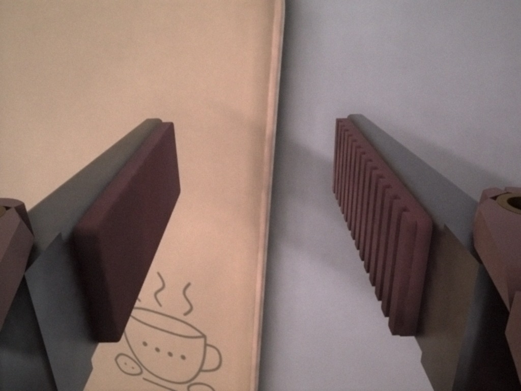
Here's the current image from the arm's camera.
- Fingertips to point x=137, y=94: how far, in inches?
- 3.8 inches.
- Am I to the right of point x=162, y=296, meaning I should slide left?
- Yes.
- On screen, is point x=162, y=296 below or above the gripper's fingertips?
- Below.
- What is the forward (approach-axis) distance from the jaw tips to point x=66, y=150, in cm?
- 9.8 centimeters.
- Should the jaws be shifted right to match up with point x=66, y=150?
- No.
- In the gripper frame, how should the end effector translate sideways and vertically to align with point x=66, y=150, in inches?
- Left 3.7 inches / down 1.2 inches.
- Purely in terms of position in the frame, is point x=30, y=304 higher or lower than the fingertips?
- Lower.
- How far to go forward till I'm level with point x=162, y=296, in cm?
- 7.3 centimeters.
